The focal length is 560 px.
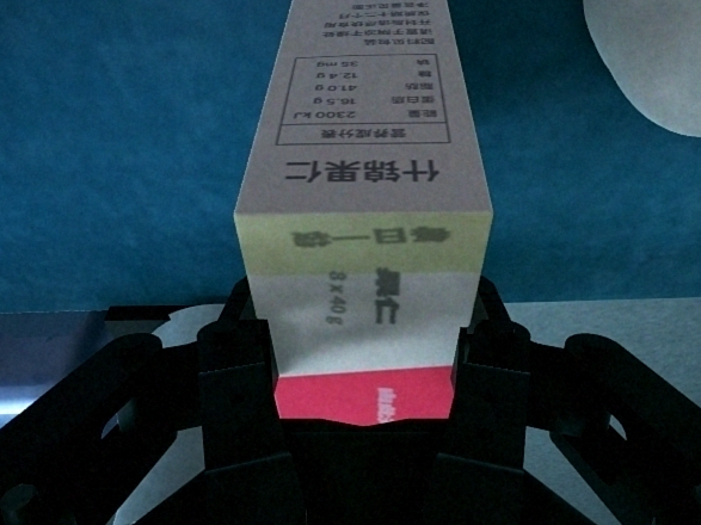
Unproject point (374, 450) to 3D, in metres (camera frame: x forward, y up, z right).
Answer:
(0.091, -0.031, 0.004)

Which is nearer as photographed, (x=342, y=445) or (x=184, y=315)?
(x=342, y=445)

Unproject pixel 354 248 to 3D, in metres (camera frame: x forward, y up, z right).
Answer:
(0.113, 0.003, 0.001)

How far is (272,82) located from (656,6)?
0.155 m

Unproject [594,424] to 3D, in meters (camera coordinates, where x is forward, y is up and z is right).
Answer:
(0.116, -0.034, 0.051)

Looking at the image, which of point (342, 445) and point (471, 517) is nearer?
point (471, 517)

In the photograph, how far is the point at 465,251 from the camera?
0.112 metres

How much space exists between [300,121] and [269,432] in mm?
73

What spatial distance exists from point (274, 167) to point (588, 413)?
8.3 cm

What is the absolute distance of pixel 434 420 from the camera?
9.9cm

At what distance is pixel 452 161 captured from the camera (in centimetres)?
11.7

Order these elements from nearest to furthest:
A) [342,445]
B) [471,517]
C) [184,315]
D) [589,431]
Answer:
[471,517] < [342,445] < [589,431] < [184,315]

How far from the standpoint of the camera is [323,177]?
4.52 inches

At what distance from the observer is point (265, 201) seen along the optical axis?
11.0cm

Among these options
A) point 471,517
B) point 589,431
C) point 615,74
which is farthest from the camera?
point 615,74

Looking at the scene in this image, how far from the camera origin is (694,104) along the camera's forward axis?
0.223 metres

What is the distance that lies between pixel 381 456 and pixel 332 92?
0.088 metres

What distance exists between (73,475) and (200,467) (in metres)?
0.249

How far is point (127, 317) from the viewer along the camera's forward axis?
0.405 metres

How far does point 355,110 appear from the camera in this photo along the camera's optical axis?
132 millimetres

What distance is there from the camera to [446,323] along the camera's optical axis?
129 millimetres

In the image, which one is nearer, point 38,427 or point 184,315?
point 38,427
